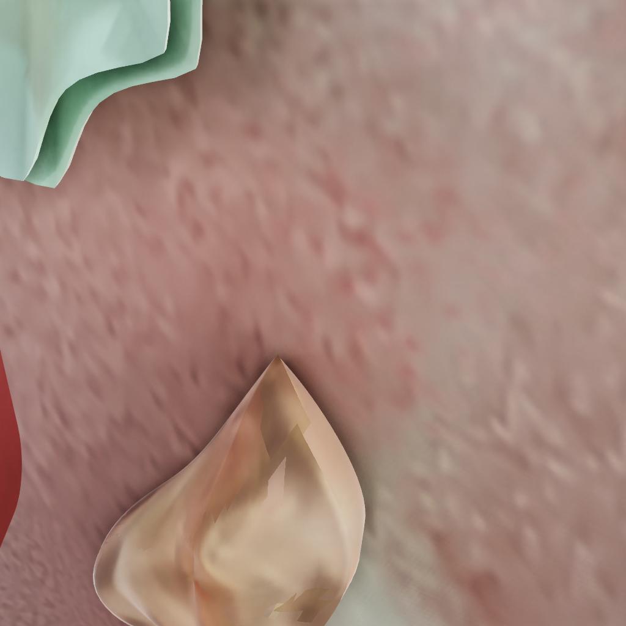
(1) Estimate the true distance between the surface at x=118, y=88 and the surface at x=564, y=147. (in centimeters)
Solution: approx 9.2 cm
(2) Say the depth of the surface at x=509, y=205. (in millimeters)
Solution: It's about 152 mm away.
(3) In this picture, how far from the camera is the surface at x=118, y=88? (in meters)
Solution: Around 0.136 m.
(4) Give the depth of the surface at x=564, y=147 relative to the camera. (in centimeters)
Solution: I'd estimate 14.4 cm.
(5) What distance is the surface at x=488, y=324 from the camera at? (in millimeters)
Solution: About 163 mm from the camera.
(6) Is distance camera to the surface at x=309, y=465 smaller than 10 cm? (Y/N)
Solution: N
